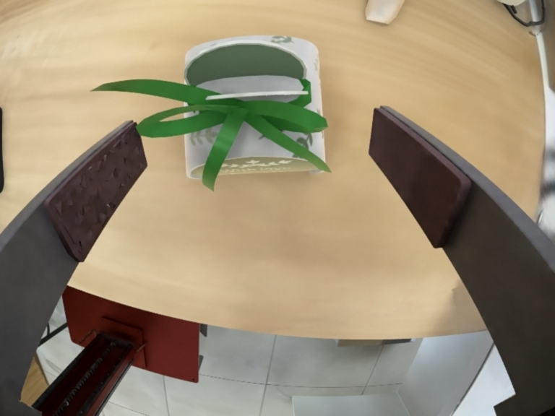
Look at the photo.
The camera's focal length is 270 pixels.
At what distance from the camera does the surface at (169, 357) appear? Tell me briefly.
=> Approximately 758 millimeters.
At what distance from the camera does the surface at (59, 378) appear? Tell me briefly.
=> Approximately 432 millimeters.
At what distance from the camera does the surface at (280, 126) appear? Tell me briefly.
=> Approximately 92 millimeters.
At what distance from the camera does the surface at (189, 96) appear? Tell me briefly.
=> Approximately 74 millimeters.
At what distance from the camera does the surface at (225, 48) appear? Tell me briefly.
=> Approximately 69 millimeters.
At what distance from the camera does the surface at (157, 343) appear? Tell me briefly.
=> Approximately 749 millimeters.
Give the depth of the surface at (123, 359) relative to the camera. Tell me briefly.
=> Roughly 616 millimeters.
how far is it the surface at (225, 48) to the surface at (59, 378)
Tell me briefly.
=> It comes to 844 millimeters.
